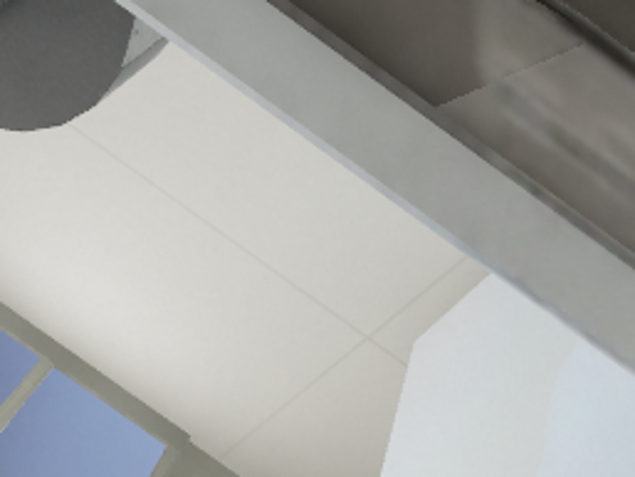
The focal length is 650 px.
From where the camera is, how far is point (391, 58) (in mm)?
263

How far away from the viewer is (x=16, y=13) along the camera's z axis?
0.695 meters

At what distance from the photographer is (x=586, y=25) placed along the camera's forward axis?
8.99 inches

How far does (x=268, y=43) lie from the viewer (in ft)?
0.859

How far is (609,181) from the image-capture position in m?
0.268

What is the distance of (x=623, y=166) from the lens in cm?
26.1

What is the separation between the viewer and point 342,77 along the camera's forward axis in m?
0.267

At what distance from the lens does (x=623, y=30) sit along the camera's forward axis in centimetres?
24.1

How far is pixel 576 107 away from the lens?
0.250 metres
